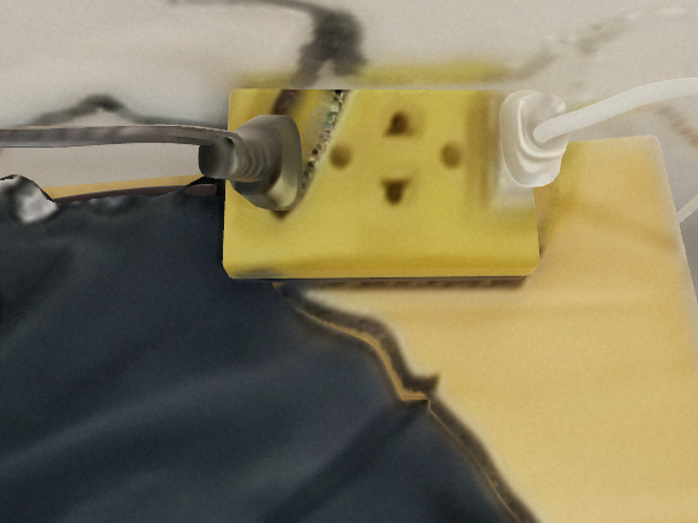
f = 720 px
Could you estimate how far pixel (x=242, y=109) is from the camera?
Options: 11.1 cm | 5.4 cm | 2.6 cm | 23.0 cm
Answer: 23.0 cm
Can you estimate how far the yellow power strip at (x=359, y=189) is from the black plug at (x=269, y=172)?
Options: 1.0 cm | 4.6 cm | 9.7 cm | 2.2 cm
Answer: 4.6 cm
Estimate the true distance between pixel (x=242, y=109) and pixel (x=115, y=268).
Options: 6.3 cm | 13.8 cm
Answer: 6.3 cm
